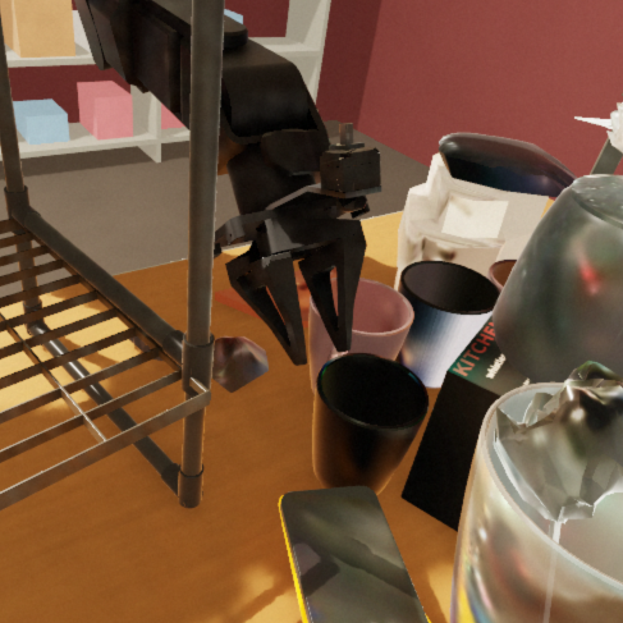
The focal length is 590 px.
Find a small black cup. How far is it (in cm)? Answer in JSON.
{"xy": [379, 429], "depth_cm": 39.8}
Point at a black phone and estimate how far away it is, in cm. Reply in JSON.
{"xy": [386, 617], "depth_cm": 35.1}
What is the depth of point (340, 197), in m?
0.321
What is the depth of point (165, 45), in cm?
45.6
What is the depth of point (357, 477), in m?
0.436
